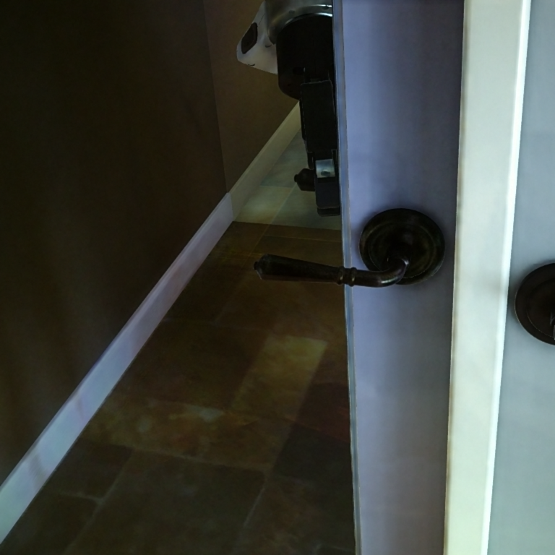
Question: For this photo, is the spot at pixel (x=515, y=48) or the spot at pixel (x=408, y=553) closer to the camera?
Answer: The spot at pixel (x=515, y=48).

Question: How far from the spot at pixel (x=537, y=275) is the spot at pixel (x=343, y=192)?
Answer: 16.5 centimetres.

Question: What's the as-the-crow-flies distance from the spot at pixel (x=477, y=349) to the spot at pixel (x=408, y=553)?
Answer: 33.4 centimetres.

